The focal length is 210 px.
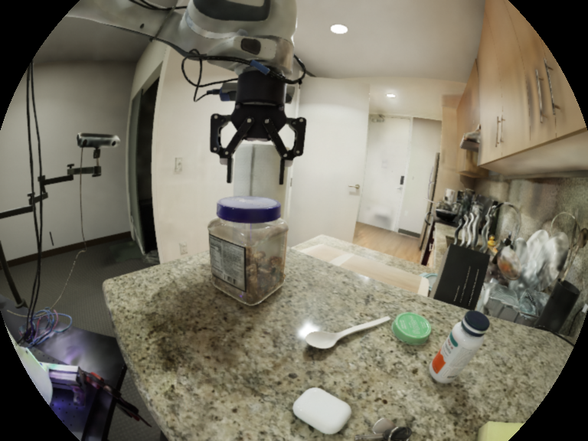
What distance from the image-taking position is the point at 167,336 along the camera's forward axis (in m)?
0.244

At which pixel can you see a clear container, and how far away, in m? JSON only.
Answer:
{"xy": [232, 256], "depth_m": 0.332}

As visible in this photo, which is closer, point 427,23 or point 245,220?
point 245,220

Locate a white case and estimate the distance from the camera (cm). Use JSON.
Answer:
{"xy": [319, 413], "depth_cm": 15.1}

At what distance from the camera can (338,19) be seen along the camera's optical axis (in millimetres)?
1132

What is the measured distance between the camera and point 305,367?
0.764 feet

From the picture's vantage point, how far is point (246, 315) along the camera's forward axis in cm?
32.5

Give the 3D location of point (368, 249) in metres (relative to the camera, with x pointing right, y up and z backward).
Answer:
(0.343, -0.136, -0.927)

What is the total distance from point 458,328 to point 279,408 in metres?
0.236

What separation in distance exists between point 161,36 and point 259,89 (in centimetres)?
22.2

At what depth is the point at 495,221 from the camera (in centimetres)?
114.3

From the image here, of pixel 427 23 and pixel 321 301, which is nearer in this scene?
pixel 321 301

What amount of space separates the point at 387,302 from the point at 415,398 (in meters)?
0.222

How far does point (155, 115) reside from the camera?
1254 millimetres

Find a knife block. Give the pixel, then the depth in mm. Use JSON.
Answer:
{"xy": [442, 291], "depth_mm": 424}

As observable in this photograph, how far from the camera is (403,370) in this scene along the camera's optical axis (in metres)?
0.217

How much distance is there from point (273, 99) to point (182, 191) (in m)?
1.569

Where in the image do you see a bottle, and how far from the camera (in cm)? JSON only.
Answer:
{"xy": [445, 357], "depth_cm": 18.3}

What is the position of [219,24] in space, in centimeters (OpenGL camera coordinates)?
(-9.7, 25.5, -17.8)

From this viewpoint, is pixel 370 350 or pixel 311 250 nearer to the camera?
pixel 370 350

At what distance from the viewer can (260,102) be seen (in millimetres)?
253
